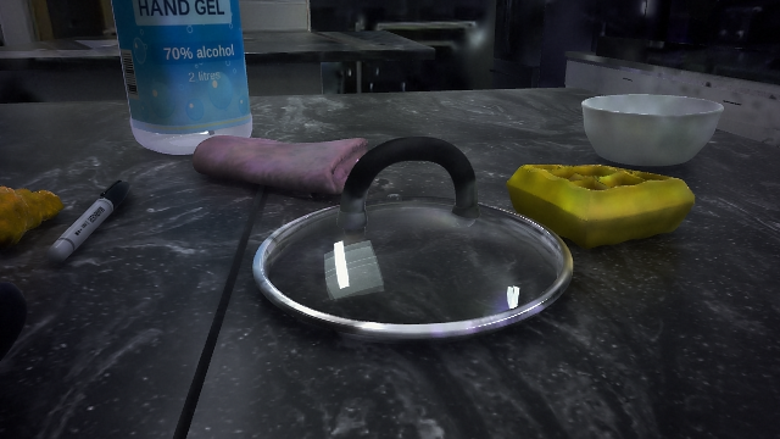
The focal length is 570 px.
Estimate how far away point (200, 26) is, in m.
0.526
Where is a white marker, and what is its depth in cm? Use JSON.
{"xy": [67, 249], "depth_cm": 32.7}
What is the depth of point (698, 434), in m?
0.190
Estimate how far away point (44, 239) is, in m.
0.360
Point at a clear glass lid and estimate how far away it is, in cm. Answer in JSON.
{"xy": [319, 267], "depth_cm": 26.9}
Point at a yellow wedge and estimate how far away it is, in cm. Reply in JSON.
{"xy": [609, 220], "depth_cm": 32.4}
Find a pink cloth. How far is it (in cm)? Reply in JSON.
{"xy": [280, 171], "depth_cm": 43.9}
